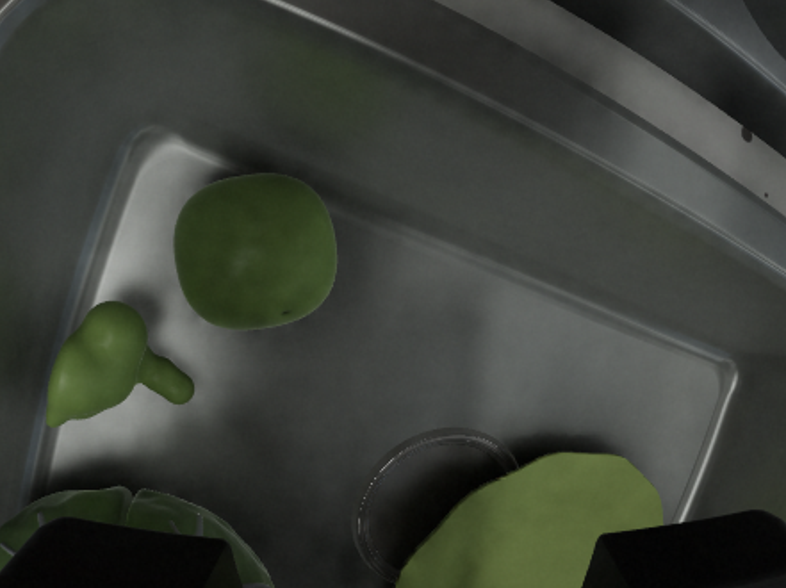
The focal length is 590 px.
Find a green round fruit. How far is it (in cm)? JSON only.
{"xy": [236, 268], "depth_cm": 10.8}
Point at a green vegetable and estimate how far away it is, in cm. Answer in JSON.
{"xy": [106, 346], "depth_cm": 11.2}
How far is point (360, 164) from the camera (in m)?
0.124
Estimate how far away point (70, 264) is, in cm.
12.3
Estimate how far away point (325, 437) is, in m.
0.146
